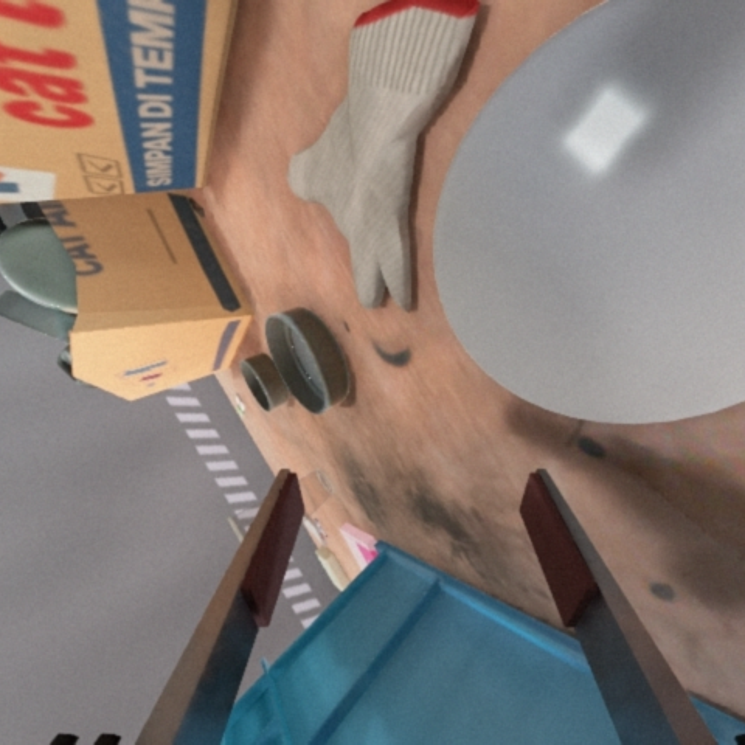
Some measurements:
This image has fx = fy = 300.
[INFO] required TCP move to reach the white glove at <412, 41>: Left: 0.0 inches, up: 6.3 inches, forward: 3.4 inches
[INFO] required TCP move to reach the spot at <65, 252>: Left: 14.3 inches, up: 2.4 inches, forward: 10.2 inches
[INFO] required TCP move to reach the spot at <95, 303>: Left: 13.2 inches, up: 0.4 inches, forward: 9.3 inches
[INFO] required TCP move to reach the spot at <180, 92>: Left: 7.0 inches, up: 7.1 inches, forward: 9.0 inches
